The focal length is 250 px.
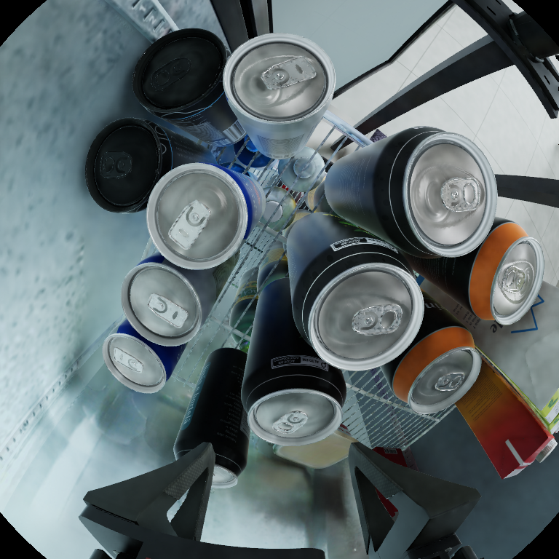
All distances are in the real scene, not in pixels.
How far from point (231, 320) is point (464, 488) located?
41.8 cm

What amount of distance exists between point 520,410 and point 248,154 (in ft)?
1.654

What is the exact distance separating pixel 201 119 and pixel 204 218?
6.4cm

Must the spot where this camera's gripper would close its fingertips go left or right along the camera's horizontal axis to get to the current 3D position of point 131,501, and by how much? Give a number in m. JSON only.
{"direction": "left", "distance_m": 0.046}

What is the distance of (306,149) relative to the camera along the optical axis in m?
0.351

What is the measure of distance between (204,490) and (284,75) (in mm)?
198

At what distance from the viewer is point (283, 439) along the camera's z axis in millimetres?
137

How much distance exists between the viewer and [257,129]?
4.22 inches

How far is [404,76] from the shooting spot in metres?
1.014

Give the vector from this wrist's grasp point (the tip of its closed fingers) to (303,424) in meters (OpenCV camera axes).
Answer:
(0.013, -0.010, 0.017)

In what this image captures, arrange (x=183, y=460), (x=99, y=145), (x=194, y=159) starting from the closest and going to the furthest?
(x=183, y=460), (x=99, y=145), (x=194, y=159)

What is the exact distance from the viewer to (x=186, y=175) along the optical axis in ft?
0.344

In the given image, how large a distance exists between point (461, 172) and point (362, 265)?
0.062m

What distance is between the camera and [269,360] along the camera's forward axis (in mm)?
135

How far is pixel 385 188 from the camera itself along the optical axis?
0.093 meters

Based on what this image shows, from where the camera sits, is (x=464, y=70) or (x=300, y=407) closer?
(x=300, y=407)

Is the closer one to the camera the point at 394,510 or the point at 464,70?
the point at 464,70

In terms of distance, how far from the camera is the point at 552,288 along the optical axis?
0.099 metres

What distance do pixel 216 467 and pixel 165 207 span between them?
0.190m

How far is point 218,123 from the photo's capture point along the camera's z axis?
0.138m

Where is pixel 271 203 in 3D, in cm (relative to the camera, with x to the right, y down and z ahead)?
(-1.1, -10.7, 34.3)

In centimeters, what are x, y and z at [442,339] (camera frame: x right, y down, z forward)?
(9.2, 3.4, 11.9)

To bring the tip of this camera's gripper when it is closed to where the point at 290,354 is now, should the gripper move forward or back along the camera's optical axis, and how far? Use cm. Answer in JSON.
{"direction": "forward", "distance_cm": 2.2}

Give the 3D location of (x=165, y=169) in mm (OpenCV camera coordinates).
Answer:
(-60, -58, 115)

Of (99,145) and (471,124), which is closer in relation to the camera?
(99,145)

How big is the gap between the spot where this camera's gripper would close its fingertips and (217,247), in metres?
0.114

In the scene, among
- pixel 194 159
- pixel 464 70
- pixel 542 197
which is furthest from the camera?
pixel 542 197
